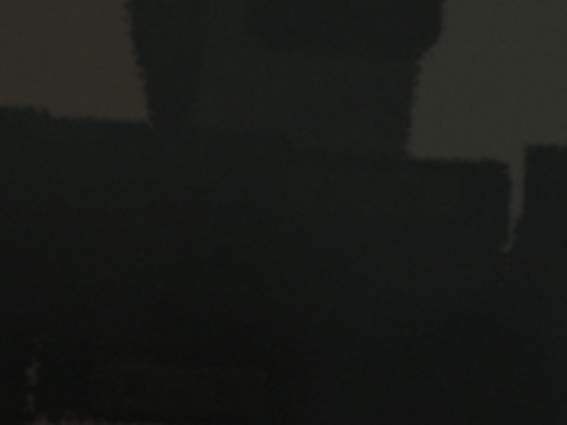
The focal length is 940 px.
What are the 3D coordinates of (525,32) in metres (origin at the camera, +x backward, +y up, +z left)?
(-0.100, 0.019, -0.026)

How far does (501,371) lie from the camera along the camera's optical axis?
0.111 metres

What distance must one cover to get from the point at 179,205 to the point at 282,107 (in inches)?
0.63

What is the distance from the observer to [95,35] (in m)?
0.101

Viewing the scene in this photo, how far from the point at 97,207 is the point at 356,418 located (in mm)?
39

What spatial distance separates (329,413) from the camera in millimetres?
112

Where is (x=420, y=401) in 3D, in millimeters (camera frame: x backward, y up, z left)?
(-112, -23, -16)

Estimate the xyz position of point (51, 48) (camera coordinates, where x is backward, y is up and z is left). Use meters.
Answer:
(-0.102, 0.018, 0.025)

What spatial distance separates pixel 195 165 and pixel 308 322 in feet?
0.074

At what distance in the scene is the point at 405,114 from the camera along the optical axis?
103mm

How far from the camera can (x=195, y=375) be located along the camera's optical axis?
4.39 inches

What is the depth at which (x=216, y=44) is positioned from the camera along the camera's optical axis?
10.1 centimetres

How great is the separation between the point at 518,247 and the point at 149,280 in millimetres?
42

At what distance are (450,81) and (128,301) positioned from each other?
0.044 m

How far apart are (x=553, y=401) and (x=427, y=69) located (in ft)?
0.140

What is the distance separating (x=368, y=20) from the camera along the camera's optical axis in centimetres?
10.0

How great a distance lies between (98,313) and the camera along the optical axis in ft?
0.360

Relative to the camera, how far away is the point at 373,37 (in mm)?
101
